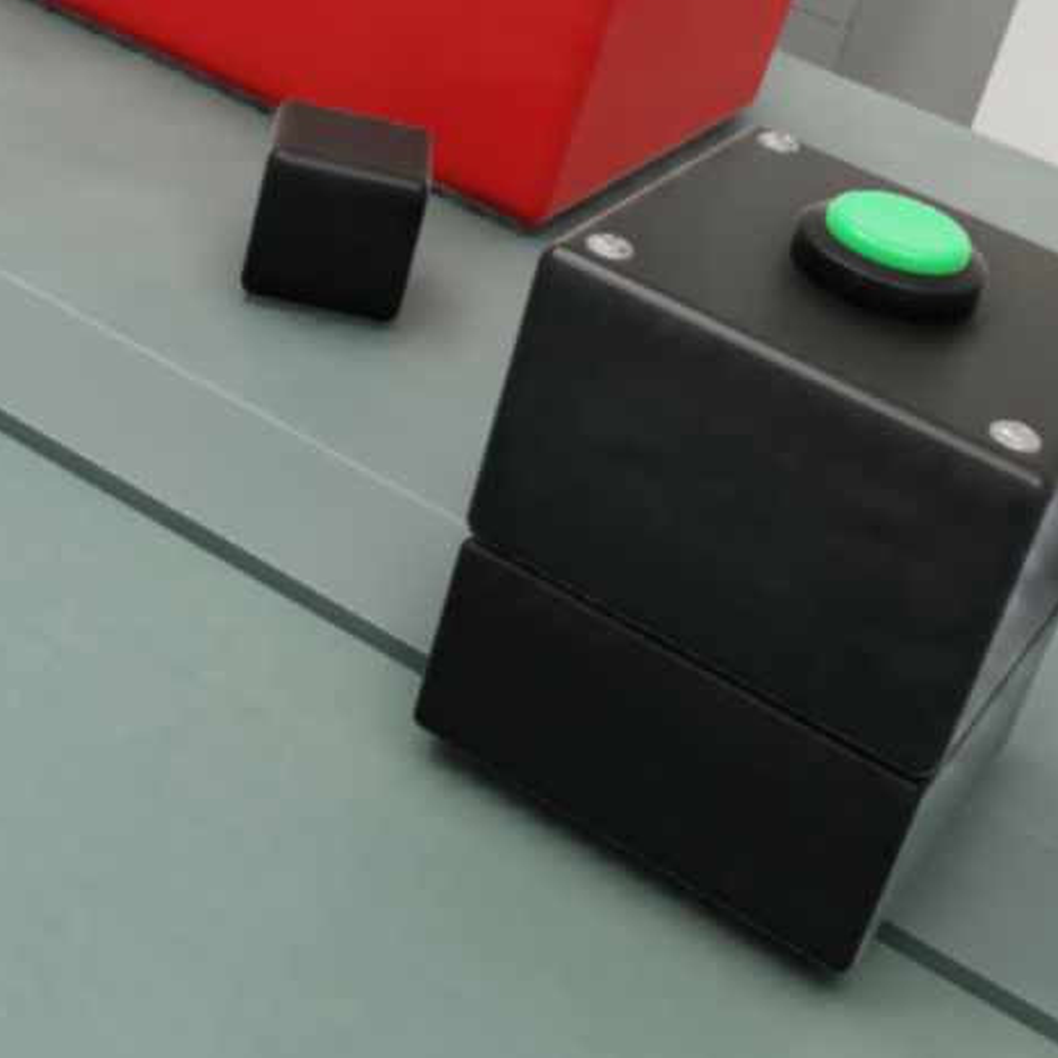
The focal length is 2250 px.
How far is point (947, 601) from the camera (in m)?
0.26
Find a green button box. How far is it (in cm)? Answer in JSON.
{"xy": [822, 381], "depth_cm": 26.4}
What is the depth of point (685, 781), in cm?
29.0
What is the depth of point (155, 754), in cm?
30.4
